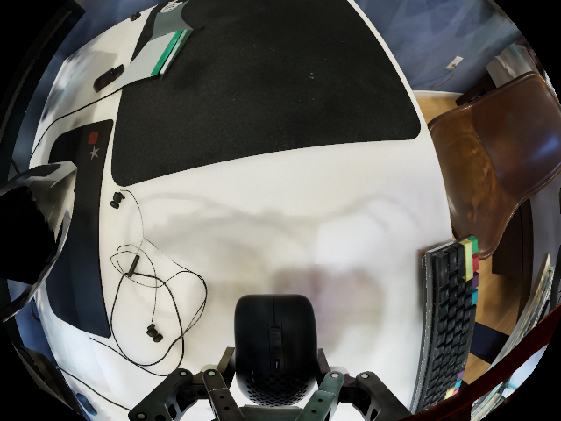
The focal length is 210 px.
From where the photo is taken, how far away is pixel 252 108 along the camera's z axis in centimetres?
20.6

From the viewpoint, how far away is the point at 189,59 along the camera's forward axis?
213 mm

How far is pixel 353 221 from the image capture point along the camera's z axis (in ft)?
0.655

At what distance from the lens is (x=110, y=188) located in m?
0.197

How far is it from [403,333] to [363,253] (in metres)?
0.124

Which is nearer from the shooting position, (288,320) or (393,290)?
(288,320)

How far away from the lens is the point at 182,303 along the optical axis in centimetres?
18.7

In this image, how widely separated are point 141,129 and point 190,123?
71 mm

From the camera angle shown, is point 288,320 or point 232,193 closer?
point 288,320

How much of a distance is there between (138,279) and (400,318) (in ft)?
1.004

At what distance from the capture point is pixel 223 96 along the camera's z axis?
0.207 m

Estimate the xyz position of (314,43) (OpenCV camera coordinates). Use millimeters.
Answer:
(47, -233, 219)

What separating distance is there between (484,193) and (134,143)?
0.988 metres

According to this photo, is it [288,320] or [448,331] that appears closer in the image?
[288,320]

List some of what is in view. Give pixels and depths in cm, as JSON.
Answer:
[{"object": "black keyboard", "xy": [458, 278], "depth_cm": 16.5}, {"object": "black wired earphones", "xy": [133, 264], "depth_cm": 18.2}, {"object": "black computer mouse", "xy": [263, 349], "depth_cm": 11.6}]

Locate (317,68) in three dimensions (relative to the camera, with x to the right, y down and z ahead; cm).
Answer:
(4.7, -17.8, 21.4)

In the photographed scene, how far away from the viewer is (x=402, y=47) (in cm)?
60.0

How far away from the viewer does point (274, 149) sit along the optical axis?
0.662 feet
